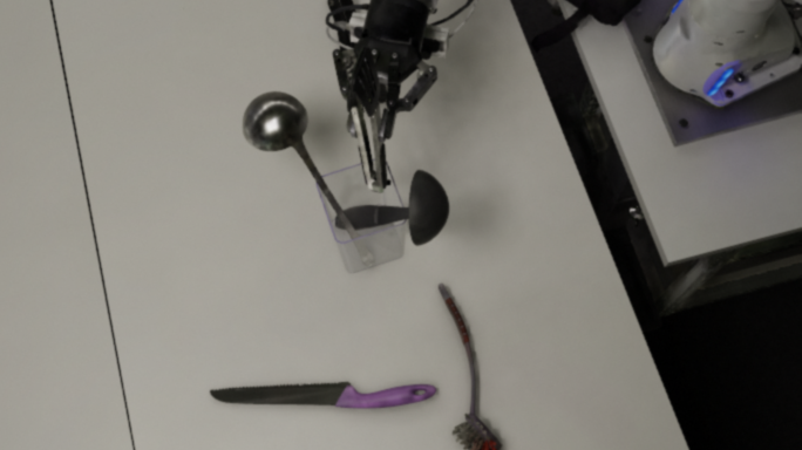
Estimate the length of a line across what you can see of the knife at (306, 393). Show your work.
Real size ≈ 31.7 cm
Edges: (210, 391), (429, 397)
Size in the image = sqrt((429 - 210)^2 + (397 - 391)^2) = 219 px
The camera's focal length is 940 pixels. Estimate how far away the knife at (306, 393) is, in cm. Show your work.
Distance from the camera = focal length * real size / size in the image = 940 * 31.7 / 219 = 136.1 cm
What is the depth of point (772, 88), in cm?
145.4
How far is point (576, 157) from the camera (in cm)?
214.5
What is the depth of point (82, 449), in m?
1.349
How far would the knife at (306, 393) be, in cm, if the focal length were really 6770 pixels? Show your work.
Distance from the camera = focal length * real size / size in the image = 6770 * 31.7 / 219 = 979.9 cm
